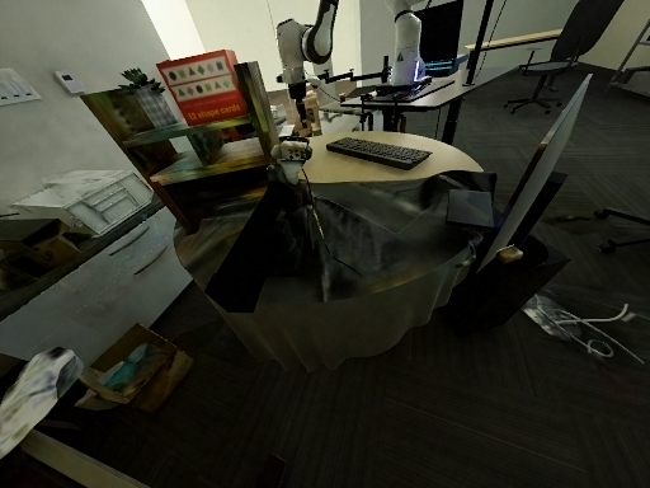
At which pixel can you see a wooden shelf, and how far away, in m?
(194, 192), 0.607 m

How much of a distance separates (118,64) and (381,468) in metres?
2.53

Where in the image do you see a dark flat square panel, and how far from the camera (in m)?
[469,205], 0.509 m

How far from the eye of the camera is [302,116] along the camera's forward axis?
916 millimetres

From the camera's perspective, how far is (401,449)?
29.04 inches

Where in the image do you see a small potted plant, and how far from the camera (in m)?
(154, 108), 0.472 m

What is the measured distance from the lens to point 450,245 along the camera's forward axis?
44.2 cm

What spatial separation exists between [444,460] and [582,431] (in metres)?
0.48

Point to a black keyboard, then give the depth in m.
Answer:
[385, 151], 0.790 m

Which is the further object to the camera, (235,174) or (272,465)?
(272,465)

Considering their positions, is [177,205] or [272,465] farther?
[272,465]

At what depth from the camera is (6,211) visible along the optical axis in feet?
3.35

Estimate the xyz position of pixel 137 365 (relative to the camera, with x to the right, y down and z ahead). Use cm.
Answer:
(-85.9, 55.6, 94.9)

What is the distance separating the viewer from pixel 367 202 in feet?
2.00

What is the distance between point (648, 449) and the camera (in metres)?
0.66

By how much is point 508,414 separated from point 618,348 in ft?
1.89

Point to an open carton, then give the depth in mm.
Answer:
(160, 364), 938 mm

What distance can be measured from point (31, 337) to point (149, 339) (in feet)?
1.42

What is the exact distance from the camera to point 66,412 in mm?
995

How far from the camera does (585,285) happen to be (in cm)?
105.6

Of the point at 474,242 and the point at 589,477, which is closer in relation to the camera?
the point at 474,242

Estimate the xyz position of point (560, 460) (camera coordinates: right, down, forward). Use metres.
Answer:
(0.758, 0.697, 0.666)
